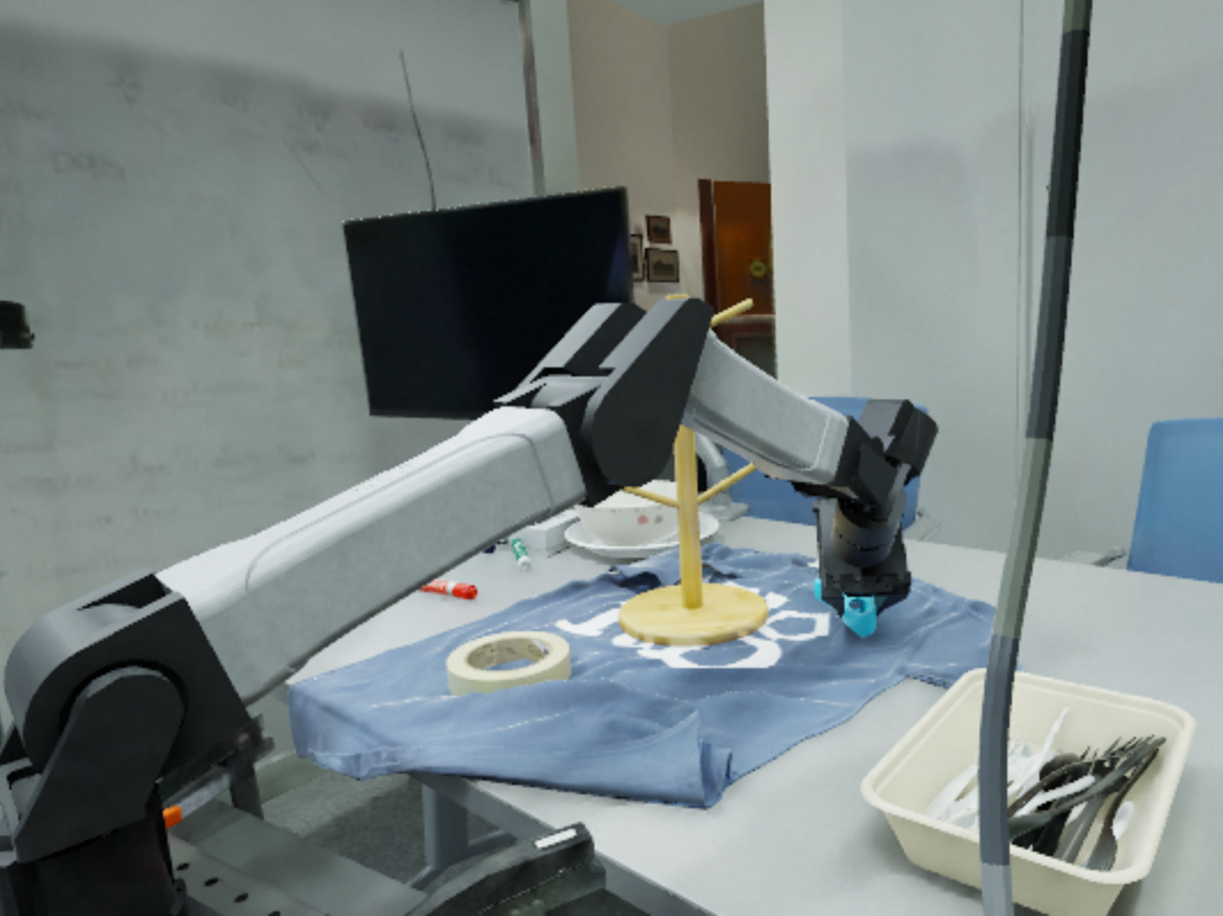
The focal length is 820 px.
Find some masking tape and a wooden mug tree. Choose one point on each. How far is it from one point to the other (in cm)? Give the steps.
Masking tape: pixel (549, 655), depth ≈ 76.2 cm
Wooden mug tree: pixel (645, 618), depth ≈ 87.7 cm
Gap across the image ≈ 8.6 cm
Depth gap = 87.7 − 76.2 = 11.5 cm
Distance = √(gap across the image² + depth gap²) = √(8.6² + 11.5²) = 14.4 cm
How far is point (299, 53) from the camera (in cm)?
171.7
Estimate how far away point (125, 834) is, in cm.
32.2
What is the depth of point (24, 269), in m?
1.394
